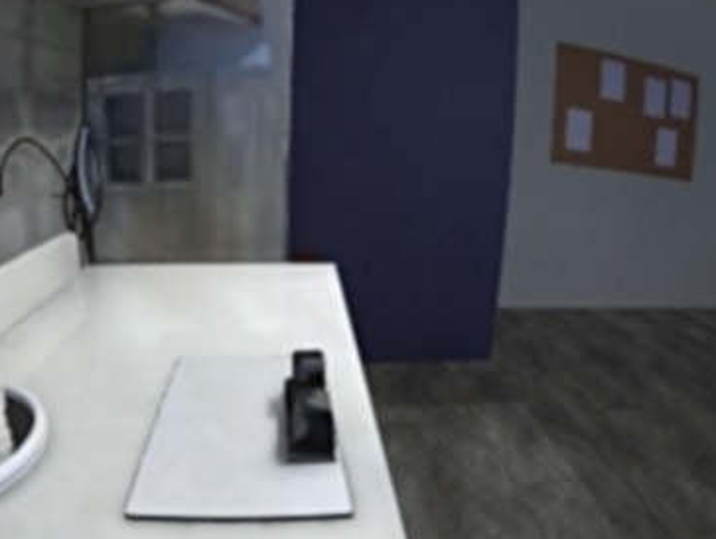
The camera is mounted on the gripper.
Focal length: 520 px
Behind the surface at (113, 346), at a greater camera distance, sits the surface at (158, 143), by 410 mm.
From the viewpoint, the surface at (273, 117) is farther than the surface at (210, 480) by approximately 717 mm.
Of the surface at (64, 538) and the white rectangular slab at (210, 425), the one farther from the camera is the white rectangular slab at (210, 425).
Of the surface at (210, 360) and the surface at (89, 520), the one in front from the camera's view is the surface at (89, 520).
